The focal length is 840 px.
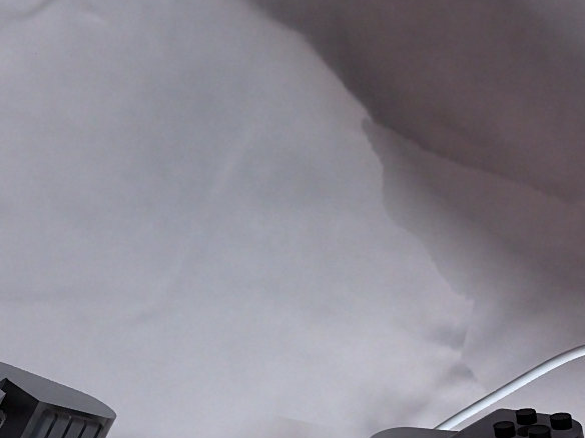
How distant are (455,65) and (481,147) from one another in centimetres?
3.3

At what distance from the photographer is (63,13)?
305mm

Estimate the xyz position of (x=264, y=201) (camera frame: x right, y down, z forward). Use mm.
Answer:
(-11, -7, 328)

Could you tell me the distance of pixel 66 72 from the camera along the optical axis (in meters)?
0.310

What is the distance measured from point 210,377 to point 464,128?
14.1 centimetres

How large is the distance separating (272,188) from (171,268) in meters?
0.051

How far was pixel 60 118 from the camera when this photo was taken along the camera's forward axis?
31.5 centimetres

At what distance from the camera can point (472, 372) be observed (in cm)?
35.2

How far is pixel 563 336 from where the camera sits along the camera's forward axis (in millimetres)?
351

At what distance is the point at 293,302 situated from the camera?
340 millimetres

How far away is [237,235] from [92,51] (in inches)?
3.52

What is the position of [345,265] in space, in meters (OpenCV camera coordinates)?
(0.021, 0.018, 0.337)

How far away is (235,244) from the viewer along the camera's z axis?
33.2cm

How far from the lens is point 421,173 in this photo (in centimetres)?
33.0

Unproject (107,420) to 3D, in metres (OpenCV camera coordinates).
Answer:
(-0.038, 0.041, 0.170)

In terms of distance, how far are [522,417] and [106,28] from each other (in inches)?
8.37

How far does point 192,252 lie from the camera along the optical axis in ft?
1.088
